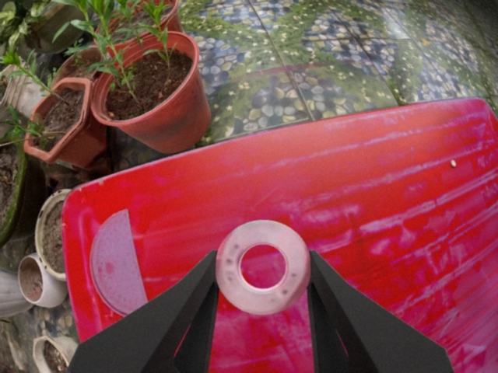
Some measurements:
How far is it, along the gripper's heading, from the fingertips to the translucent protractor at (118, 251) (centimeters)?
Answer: 6.1 centimeters.
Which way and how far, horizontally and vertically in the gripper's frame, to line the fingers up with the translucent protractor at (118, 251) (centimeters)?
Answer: 13.3 centimeters to the left, 6.6 centimeters down.
